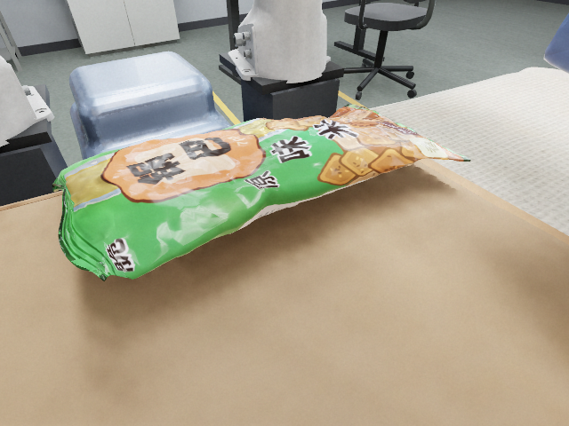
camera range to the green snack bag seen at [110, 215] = 12.5 cm.
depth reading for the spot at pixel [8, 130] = 43.6 cm.
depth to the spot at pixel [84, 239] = 11.8 cm.
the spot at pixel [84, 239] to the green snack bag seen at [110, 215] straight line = 1.2 cm.
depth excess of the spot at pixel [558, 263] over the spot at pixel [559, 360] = 3.4 cm.
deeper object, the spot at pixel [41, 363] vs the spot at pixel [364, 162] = The spot at pixel [364, 162].
